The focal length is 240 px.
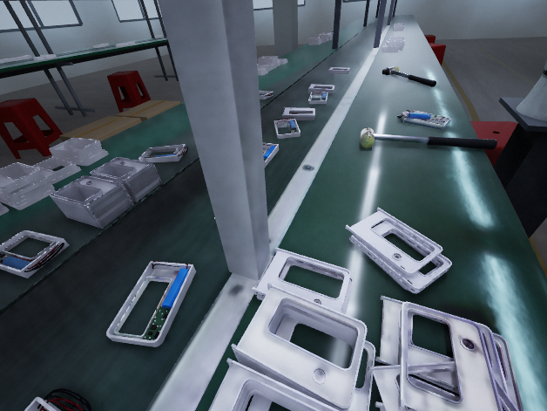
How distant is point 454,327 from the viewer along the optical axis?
23.0 centimetres

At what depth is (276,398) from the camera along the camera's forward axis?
7.59 inches

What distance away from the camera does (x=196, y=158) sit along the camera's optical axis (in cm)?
58.1

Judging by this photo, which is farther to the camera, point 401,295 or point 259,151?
point 401,295

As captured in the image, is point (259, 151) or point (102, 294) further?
point (102, 294)

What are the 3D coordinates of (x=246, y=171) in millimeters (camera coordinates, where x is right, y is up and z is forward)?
(-22, 28, 200)

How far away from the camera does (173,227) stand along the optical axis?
1.321 ft

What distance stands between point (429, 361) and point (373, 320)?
5.6cm

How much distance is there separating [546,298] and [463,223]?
0.395 ft

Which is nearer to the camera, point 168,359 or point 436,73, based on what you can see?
point 168,359

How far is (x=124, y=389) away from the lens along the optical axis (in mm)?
229

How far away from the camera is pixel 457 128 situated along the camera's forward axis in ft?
1.99

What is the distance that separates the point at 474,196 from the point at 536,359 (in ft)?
0.84

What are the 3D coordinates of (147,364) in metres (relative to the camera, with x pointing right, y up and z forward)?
(-0.127, -0.159, 0.244)

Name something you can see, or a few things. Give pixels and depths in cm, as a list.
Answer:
- white housing [162, 324]: 27.1 cm
- mallet [366, 137]: 53.9 cm

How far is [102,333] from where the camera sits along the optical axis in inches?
10.70

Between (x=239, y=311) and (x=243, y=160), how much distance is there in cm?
17.5

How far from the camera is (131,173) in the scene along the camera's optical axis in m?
0.45
